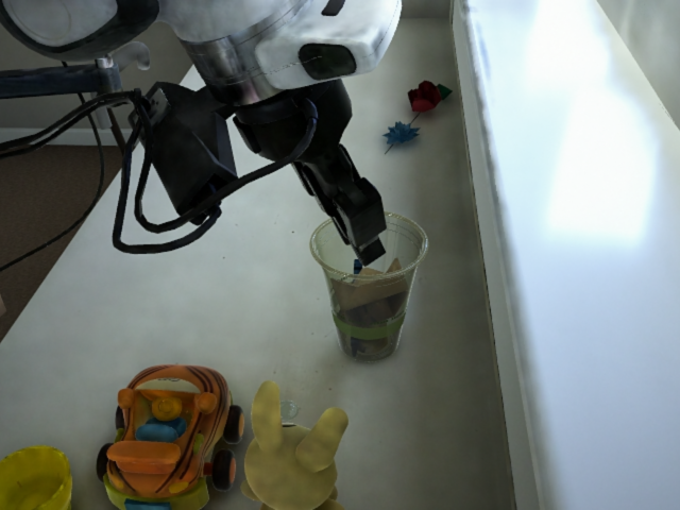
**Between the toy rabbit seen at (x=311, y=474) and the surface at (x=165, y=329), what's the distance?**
Approx. 28.9 cm.

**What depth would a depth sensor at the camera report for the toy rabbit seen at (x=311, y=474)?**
Approx. 41.6 cm.

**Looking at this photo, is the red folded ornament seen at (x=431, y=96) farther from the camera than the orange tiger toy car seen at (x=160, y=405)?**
Yes.

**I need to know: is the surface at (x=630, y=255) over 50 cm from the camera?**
No.

